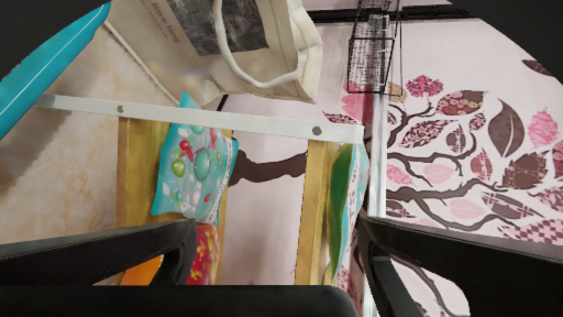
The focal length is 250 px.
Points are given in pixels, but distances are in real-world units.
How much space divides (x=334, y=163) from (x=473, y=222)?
0.401 metres

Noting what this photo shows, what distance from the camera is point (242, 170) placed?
0.623m

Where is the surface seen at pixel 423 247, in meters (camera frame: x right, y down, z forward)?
(0.035, 0.022, 0.062)

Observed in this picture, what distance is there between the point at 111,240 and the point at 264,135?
616 millimetres

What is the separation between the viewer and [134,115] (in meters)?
0.214

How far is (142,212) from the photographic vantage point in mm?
246

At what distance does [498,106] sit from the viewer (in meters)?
0.583

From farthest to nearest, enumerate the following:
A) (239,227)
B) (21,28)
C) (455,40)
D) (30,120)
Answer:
(455,40), (239,227), (30,120), (21,28)

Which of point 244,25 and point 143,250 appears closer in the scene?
point 143,250

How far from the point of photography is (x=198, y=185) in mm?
285

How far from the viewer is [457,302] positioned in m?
0.407

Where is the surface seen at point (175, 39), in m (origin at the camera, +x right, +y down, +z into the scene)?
(-0.185, -0.207, 0.440)

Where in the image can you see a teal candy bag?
[339, 199]

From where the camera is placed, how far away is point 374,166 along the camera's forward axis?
20.31 inches

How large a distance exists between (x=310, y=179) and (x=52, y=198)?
338 millimetres

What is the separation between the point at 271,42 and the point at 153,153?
24.1 centimetres

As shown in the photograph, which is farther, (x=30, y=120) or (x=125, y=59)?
(x=125, y=59)

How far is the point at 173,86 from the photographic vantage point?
0.487 meters
